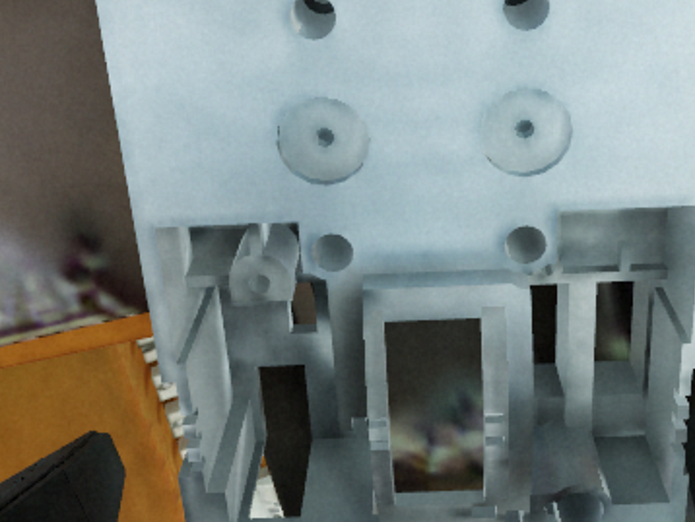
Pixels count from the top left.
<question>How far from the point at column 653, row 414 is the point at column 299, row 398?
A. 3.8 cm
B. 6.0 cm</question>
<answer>B. 6.0 cm</answer>
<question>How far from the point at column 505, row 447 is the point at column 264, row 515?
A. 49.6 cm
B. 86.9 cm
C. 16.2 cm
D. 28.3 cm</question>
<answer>A. 49.6 cm</answer>
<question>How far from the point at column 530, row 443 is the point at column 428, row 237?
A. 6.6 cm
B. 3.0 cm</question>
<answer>B. 3.0 cm</answer>
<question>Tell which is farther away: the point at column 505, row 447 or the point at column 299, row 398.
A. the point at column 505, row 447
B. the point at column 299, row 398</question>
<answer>B. the point at column 299, row 398</answer>
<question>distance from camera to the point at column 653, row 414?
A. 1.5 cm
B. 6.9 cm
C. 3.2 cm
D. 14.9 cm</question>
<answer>D. 14.9 cm</answer>
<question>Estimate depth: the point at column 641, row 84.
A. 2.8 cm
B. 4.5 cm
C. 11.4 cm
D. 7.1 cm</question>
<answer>C. 11.4 cm</answer>
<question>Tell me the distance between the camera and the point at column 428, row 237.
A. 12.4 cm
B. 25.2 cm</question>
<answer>A. 12.4 cm</answer>
